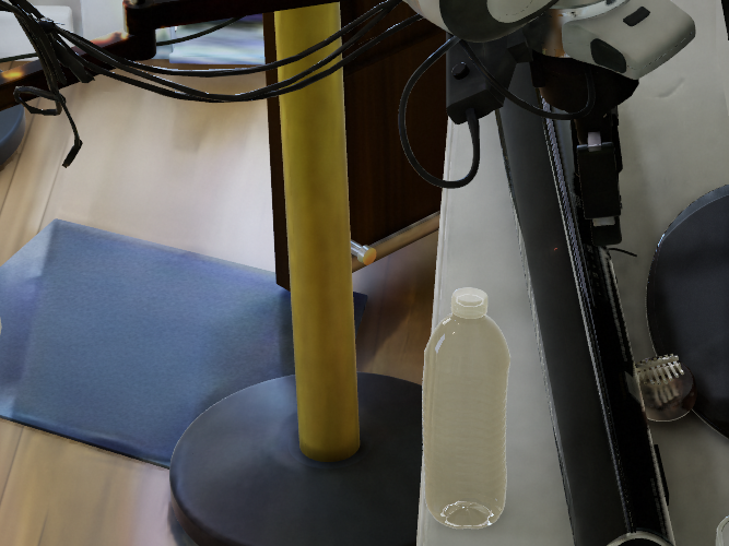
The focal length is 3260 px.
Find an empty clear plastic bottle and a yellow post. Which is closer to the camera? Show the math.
Empty clear plastic bottle: at (450, 398), depth ≈ 243.0 cm
Yellow post: at (328, 484), depth ≈ 351.4 cm
Depths: 243.0 < 351.4
Answer: empty clear plastic bottle
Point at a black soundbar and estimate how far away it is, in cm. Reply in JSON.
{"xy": [586, 317], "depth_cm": 258.1}
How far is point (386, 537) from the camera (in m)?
3.46
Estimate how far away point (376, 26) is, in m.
3.75
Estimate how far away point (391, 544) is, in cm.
345.0
